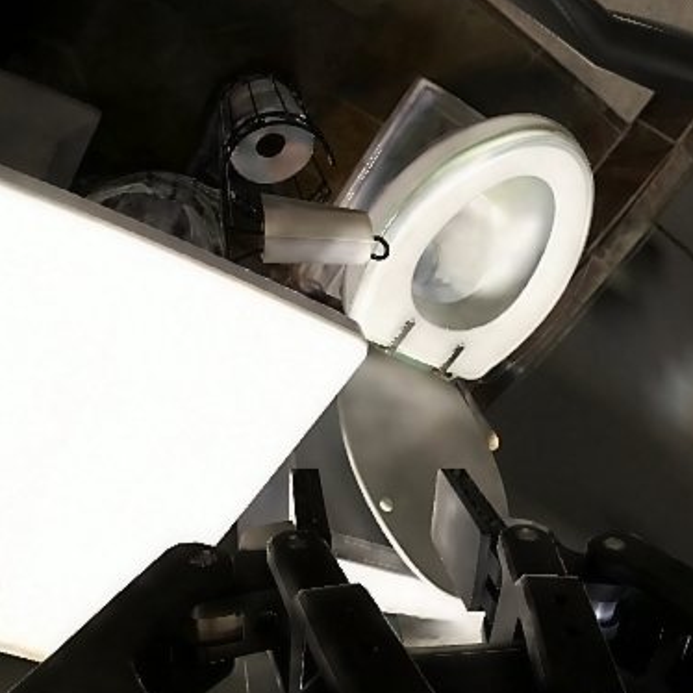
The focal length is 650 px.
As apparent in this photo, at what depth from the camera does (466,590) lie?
140 mm

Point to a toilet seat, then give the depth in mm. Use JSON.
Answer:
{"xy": [508, 160], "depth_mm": 920}

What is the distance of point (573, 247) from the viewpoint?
1038 millimetres

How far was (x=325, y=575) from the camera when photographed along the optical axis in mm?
109

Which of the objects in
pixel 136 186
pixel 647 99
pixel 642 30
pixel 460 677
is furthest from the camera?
pixel 647 99

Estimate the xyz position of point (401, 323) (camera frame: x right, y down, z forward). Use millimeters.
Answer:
(89, -38, 1056)

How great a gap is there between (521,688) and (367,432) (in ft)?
2.753

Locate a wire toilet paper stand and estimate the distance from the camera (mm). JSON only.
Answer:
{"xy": [236, 139], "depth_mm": 823}

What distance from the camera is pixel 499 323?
1.110 meters

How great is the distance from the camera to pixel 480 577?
13.5cm

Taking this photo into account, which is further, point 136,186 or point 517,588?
point 136,186

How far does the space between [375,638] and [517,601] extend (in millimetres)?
31

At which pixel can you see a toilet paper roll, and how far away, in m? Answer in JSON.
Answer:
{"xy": [334, 234], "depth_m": 0.673}

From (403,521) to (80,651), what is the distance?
786 mm

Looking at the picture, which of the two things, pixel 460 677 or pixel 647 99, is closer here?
pixel 460 677

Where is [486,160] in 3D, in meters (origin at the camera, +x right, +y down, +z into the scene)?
(0.208, -0.273, 0.911)

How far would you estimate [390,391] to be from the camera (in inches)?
40.42

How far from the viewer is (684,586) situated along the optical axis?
10.7cm

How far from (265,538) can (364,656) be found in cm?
5.4

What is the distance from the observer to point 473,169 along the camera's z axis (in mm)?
916
